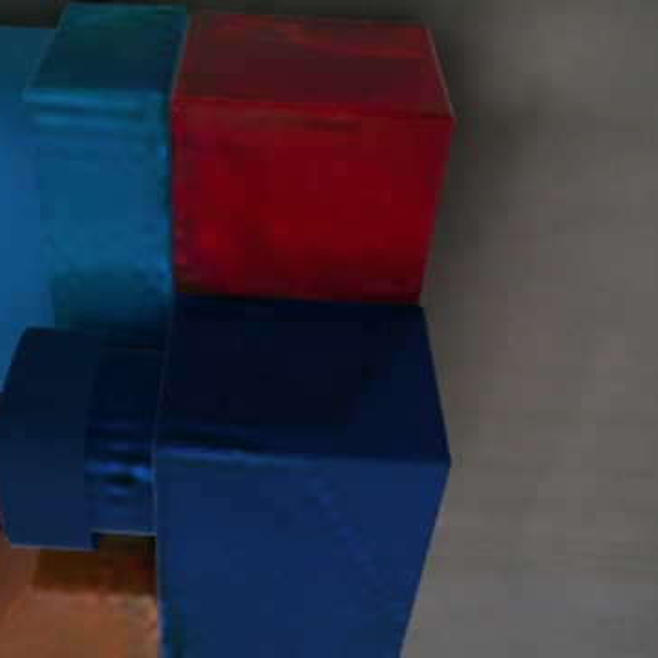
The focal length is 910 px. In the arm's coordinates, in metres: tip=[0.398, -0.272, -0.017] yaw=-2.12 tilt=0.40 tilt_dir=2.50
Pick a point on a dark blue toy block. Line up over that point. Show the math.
Dark blue toy block: at (229, 465)
Going straight down, the gripper lands at: (286, 286)
Error right in the picture ≈ -0.007 m
Error up in the picture ≈ -0.003 m
Picture right, in the arm's axes = (cos(yaw), sin(yaw)) = (cos(-2.12), sin(-2.12)) = (-0.522, -0.853)
Picture up, in the arm's axes = (-sin(yaw), cos(yaw)) = (0.853, -0.522)
Move = error right * picture right + error up * picture up = -0.007 * (-0.522, -0.853) + (-0.003) * (0.853, -0.522) = (0.001, 0.008) m
Goal = tip + move = (0.398, -0.272) + (0.001, 0.008) = (0.399, -0.264) m
Length of the move = sqrt(0.001^2 + 0.008^2) = 0.008 m
Lined up already (within 0.02 m)? 0.008 < 0.02, so yes
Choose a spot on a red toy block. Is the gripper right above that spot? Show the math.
Red toy block: at (264, 121)
Going straight down, the gripper lands at: (286, 286)
Error right in the picture ≈ -0.004 m
Error up in the picture ≈ 0.027 m
Picture right, in the arm's axes = (cos(yaw), sin(yaw)) = (cos(-2.12), sin(-2.12)) = (-0.522, -0.853)
Picture up, in the arm's axes = (-sin(yaw), cos(yaw)) = (0.853, -0.522)
Move = error right * picture right + error up * picture up = -0.004 * (-0.522, -0.853) + 0.027 * (0.853, -0.522) = (0.025, -0.011) m
Goal = tip + move = (0.398, -0.272) + (0.025, -0.011) = (0.423, -0.283) m
Length of the move = sqrt(0.025^2 + (-0.011)^2) = 0.027 m
Lined up (within 0.02 m)? 0.027 >= 0.02, so no
